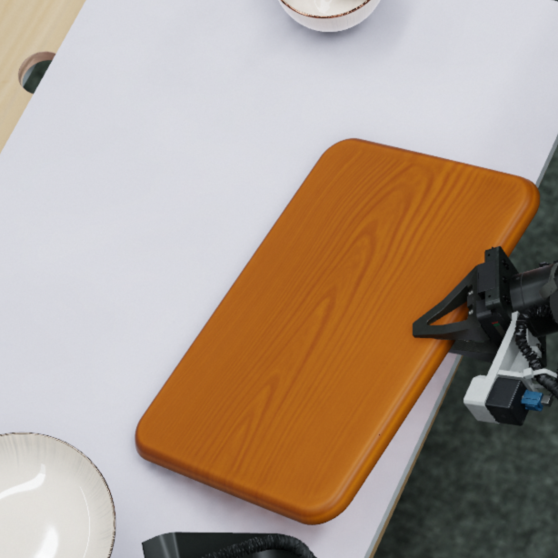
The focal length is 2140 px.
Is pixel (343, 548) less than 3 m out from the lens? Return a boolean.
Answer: True
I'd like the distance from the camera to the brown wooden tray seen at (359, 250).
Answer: Approximately 1.95 m.
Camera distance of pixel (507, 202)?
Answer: Approximately 1.89 m.
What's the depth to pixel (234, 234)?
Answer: Approximately 2.05 m.
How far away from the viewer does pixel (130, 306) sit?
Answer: Approximately 2.03 m.
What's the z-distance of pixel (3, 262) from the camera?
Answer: Approximately 2.06 m.
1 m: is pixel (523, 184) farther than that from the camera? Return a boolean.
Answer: True
